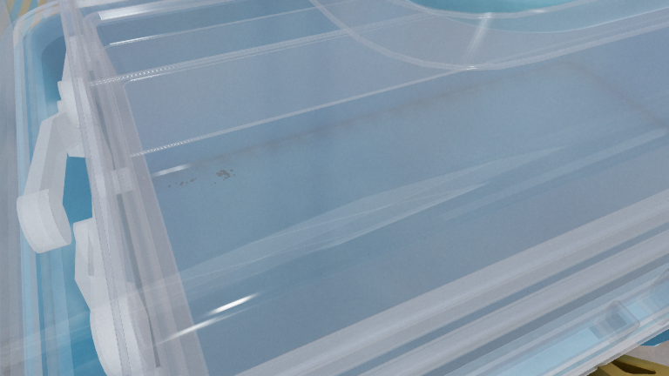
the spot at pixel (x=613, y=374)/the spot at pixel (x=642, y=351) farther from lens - The spot at pixel (x=642, y=351)
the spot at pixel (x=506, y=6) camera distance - 0.066 m
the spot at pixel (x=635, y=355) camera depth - 0.255 m
